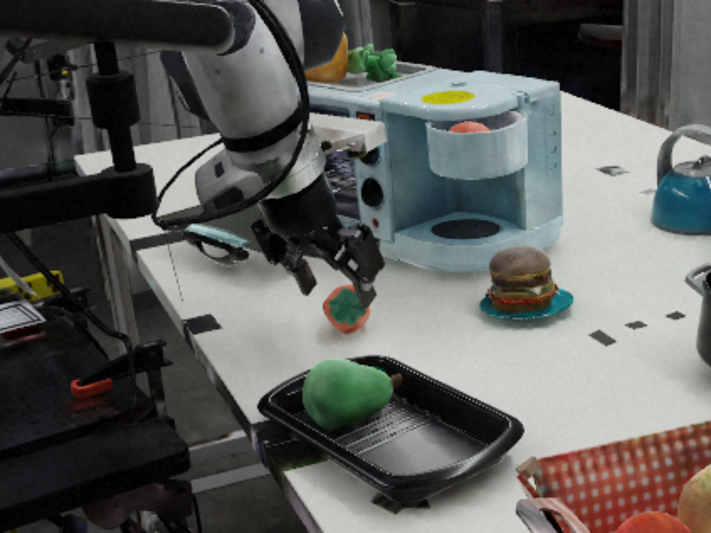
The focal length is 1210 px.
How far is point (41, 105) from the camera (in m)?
1.722
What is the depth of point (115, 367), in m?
1.302
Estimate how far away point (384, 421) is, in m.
1.126
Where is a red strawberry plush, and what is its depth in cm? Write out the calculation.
Location: (343, 310)
Opposite edges: (332, 292), (360, 327)
Apparent span = √((360 - 332)² + (327 - 292)²) = 45 px
Real span ≈ 4.8 cm
Depth = focal length × real span / apparent span = 1210 × 4.8 / 45 = 129.1 cm
